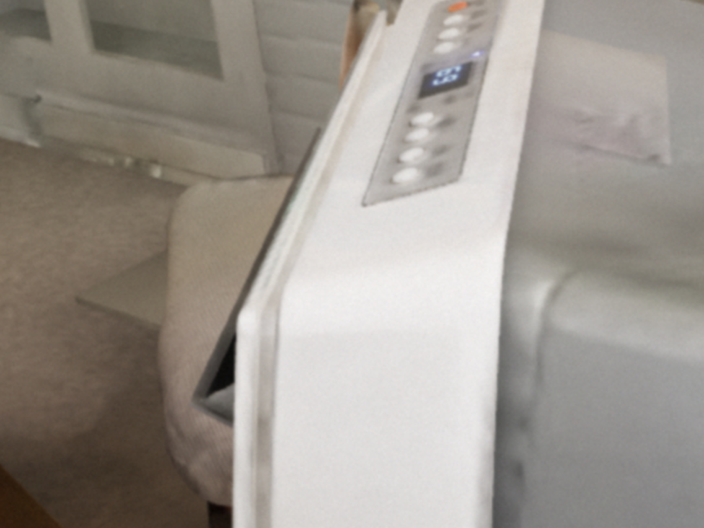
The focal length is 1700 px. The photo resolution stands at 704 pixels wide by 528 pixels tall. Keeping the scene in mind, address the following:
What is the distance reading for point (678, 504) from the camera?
73.6cm

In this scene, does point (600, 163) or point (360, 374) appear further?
point (600, 163)

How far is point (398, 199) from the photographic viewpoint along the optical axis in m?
0.769

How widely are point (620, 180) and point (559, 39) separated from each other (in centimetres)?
18.5

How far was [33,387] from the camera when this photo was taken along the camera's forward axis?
2.462 meters

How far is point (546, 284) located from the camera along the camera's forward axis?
2.307 feet

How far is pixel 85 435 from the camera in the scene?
7.587 ft

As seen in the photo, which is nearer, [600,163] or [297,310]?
[297,310]

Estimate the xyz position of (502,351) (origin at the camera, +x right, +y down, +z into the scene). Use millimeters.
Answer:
(63, 37, 713)

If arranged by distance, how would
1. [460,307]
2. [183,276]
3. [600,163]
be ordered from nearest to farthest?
[460,307] < [600,163] < [183,276]

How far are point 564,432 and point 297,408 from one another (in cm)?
11.6

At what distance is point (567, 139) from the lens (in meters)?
0.831

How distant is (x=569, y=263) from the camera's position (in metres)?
0.710

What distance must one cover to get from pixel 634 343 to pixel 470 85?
0.224 m

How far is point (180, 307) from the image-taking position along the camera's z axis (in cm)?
148.6

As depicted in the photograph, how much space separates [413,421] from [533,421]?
2.08 inches

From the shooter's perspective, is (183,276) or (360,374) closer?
(360,374)

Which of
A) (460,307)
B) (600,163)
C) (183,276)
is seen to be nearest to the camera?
(460,307)

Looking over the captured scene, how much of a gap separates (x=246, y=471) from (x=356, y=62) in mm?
342

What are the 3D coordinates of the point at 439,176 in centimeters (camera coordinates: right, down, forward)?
(4.0, -4.0, 77.5)

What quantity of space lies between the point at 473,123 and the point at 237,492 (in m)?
0.211

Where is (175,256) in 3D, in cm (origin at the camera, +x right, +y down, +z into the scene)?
(-16.8, -0.7, 162.7)

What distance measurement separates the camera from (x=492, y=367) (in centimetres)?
69.7
